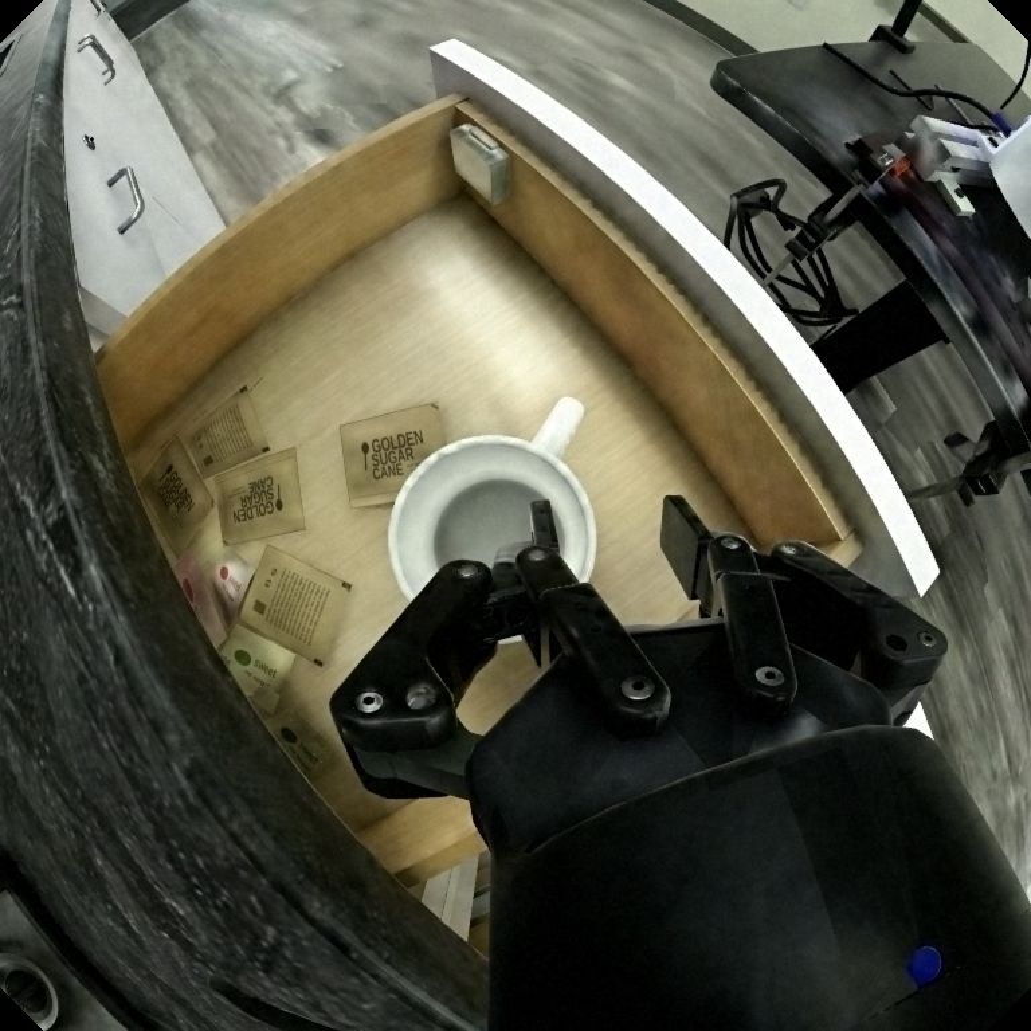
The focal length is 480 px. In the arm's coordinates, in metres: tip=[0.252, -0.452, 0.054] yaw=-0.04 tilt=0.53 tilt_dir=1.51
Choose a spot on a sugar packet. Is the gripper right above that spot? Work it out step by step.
Sugar packet: at (171, 504)
Going straight down, the gripper lands at: (575, 531)
Gap right in the image ≈ -0.263 m
Gap up in the image ≈ 0.026 m
Image right, in the arm's axes = (cos(yaw), sin(yaw)) = (cos(-0.04), sin(-0.04)) = (0.999, -0.040)
Image up, in the arm's axes = (-sin(yaw), cos(yaw)) = (0.040, 0.999)
Move = gap right × image right + gap up × image up = -0.263 × (0.999, -0.040) + 0.026 × (0.040, 0.999) = (-0.262, 0.036) m
Goal = tip + move = (0.252, -0.452) + (-0.262, 0.036) = (-0.010, -0.416) m
Distance to move = √((-0.262)² + 0.036²) = 0.264 m
Lined up (within 0.02 m)? 0.264 ≥ 0.02, so no
